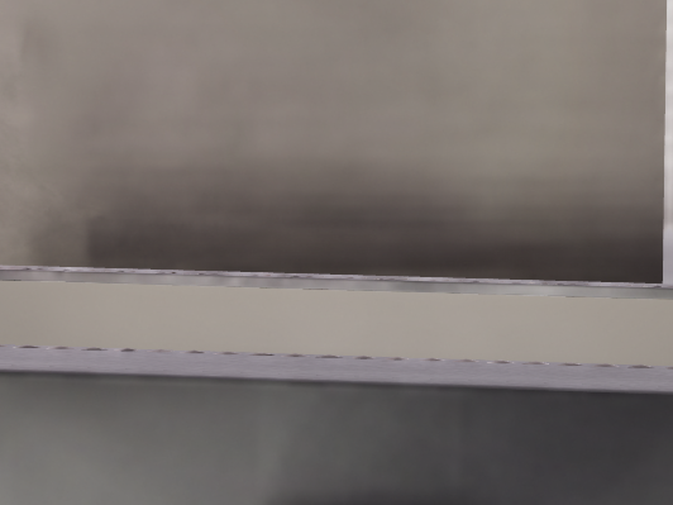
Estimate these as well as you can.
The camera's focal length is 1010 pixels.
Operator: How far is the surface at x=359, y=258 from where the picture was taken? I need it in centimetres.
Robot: ~41.5cm
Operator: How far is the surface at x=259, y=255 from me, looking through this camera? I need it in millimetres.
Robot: ~418mm
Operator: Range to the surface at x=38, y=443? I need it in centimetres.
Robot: ~12.0cm
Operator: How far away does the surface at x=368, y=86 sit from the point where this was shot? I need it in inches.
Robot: ~16.1in
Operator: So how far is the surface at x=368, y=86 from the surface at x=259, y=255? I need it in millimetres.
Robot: ~81mm
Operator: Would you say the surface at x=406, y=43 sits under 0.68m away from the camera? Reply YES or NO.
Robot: YES
